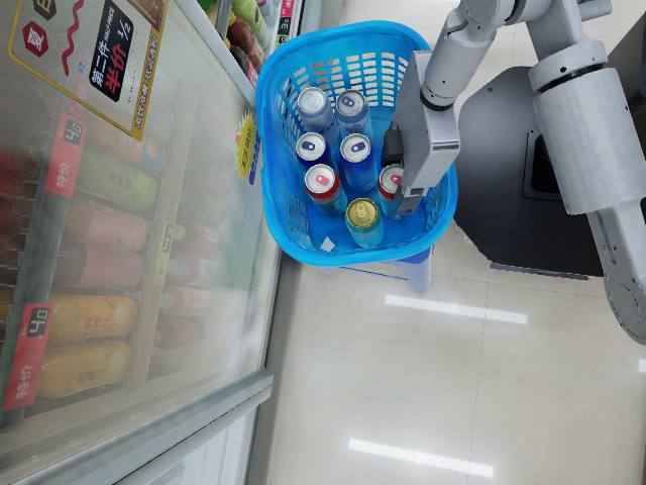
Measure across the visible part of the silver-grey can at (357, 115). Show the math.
Physical size ≈ 6.6 cm
Endpoints: (336, 119), (370, 114)
Apparent size = √((370 − 336)² + (119 − 114)²) = 34 px
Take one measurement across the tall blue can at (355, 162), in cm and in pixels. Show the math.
Physical size ≈ 6.2 cm
Endpoints: (342, 164), (375, 160)
Apparent size = √((375 − 342)² + (164 − 160)²) = 33 px
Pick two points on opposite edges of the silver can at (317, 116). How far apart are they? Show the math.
Physical size ≈ 6.2 cm
Endpoints: (303, 122), (332, 112)
Apparent size = √((332 − 303)² + (122 − 112)²) = 31 px
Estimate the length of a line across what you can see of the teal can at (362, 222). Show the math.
Physical size ≈ 6.5 cm
Endpoints: (346, 222), (382, 222)
Apparent size = 382 − 346 = 36 px
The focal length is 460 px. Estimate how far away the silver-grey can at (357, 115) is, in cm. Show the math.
Distance = focal length × physical size / apparent size = 460 × 6.6 / 34 = 89.3 cm
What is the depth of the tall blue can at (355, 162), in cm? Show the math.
Distance = focal length × physical size / apparent size = 460 × 6.2 / 33 = 86.4 cm
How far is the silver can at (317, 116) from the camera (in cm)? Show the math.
Distance = focal length × physical size / apparent size = 460 × 6.2 / 31 = 92.0 cm
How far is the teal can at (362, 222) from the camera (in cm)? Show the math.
Distance = focal length × physical size / apparent size = 460 × 6.5 / 36 = 83.1 cm
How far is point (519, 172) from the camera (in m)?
1.15
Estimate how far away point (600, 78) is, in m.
0.40
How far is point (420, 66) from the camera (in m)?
0.60
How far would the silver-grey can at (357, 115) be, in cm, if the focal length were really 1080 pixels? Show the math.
Distance = focal length × physical size / apparent size = 1080 × 6.6 / 34 = 209.6 cm
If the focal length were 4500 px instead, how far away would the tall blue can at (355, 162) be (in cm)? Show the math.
Distance = focal length × physical size / apparent size = 4500 × 6.2 / 33 = 845.5 cm
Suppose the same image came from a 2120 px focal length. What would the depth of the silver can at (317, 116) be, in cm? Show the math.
Distance = focal length × physical size / apparent size = 2120 × 6.2 / 31 = 424.0 cm
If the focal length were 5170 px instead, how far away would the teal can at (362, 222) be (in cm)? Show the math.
Distance = focal length × physical size / apparent size = 5170 × 6.5 / 36 = 933.5 cm
